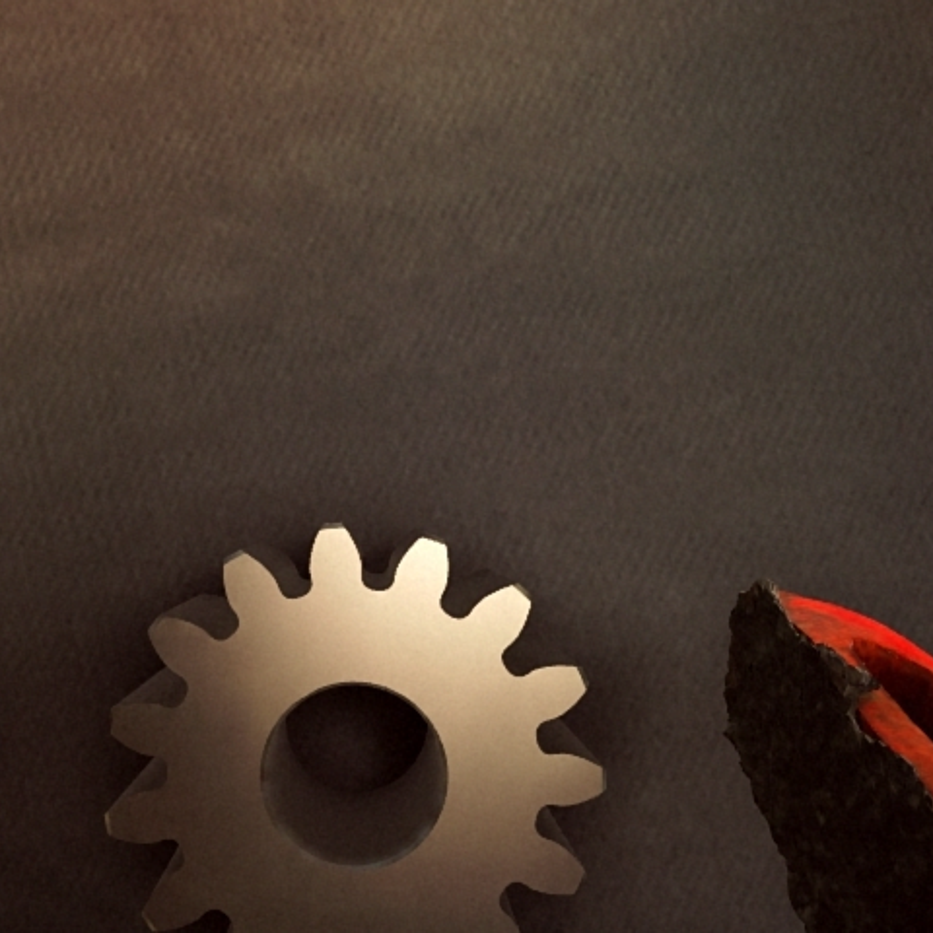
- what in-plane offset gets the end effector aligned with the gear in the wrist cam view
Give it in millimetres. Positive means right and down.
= -5, +14
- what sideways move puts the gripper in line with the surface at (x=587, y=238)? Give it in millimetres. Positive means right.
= +28
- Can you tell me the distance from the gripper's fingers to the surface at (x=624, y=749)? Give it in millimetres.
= 49
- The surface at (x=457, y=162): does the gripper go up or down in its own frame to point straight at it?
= up
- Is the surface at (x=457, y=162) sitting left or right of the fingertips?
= right
